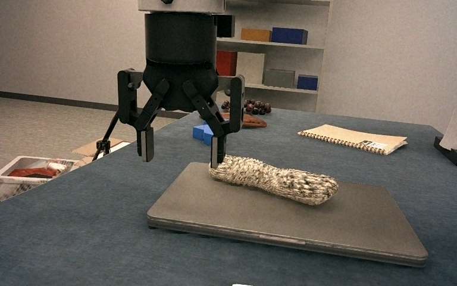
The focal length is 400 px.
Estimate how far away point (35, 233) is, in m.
0.415
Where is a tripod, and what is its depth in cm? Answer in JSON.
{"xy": [100, 145], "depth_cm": 148.0}
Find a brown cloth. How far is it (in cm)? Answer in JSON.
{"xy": [257, 122], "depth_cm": 103.2}
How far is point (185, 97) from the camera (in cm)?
42.8
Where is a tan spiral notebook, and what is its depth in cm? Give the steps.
Location: (373, 140)
Opposite edges: (301, 131), (399, 146)
Size in pixels = √((399 − 301)² + (146 − 131)²) = 99 px
Physical size ≈ 22.4 cm
Depth = focal length × physical size / size in pixels = 400 × 22.4 / 99 = 90.5 cm
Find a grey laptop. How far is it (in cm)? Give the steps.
Location: (385, 227)
Opposite edges: (165, 191), (412, 229)
Size in pixels = √((412 − 165)² + (229 − 191)²) = 250 px
Physical size ≈ 30.2 cm
Depth = focal length × physical size / size in pixels = 400 × 30.2 / 250 = 48.3 cm
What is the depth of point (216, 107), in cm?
44.7
